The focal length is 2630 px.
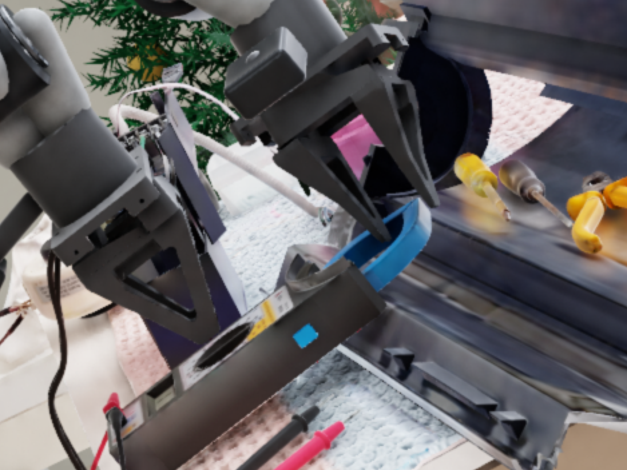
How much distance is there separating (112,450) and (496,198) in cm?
27.9

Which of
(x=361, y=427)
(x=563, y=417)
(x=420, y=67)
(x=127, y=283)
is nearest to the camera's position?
(x=563, y=417)

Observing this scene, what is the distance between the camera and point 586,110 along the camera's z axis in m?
1.676

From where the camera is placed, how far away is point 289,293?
1.488 metres

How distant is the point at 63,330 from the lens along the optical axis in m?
1.746

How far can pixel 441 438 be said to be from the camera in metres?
1.314

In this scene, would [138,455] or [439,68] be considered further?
[439,68]

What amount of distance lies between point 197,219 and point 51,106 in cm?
25.2

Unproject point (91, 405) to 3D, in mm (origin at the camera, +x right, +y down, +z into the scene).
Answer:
(-143, 110, 1700)

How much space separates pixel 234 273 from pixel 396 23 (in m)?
0.200

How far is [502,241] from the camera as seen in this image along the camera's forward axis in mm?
1478

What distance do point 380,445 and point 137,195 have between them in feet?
0.629

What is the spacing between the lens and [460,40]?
1600mm

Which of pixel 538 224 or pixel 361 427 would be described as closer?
pixel 361 427

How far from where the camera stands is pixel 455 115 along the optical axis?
5.567 feet

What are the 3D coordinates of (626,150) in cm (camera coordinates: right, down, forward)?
(18.7, -5.1, 156.6)

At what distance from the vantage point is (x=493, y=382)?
1278 millimetres
